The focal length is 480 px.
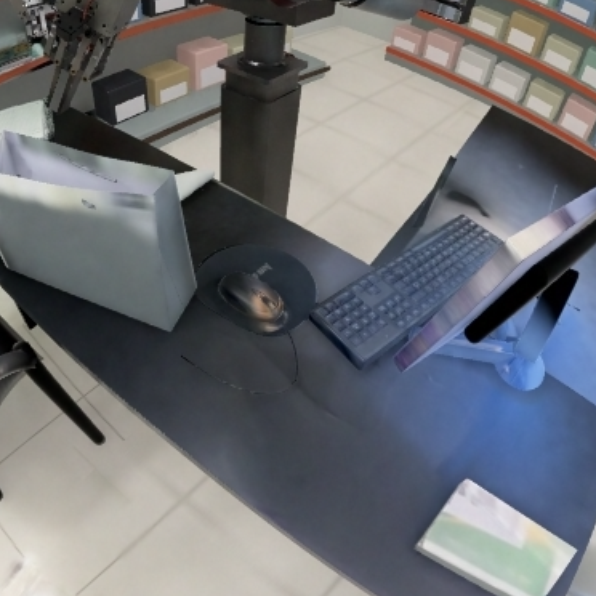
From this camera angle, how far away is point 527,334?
2.294 feet

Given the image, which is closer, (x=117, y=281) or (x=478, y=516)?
(x=478, y=516)

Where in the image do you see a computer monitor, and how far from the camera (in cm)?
[542,241], 39.2 cm

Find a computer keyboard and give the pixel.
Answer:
[393, 292]

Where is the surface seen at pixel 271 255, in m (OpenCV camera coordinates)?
(-0.046, -0.074, 0.839)

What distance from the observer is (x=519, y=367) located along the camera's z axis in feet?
2.357

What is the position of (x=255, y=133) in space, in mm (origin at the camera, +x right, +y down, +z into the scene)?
(-104, -416, 1173)

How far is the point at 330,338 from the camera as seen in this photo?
0.733m

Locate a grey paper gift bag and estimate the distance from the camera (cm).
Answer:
(87, 217), 59.5 cm

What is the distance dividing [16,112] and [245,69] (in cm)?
61.1

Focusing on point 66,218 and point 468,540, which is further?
point 66,218

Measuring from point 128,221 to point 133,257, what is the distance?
60mm

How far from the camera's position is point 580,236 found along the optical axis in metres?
0.545

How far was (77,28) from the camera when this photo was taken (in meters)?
0.409

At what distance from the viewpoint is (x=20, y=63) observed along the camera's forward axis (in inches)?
61.16

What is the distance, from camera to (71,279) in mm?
710

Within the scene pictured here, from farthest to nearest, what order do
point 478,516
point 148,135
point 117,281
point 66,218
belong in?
point 148,135
point 117,281
point 66,218
point 478,516

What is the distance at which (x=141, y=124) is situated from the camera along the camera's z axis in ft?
7.219

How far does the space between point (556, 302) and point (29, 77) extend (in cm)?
232.0

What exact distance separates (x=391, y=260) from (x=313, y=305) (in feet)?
0.560
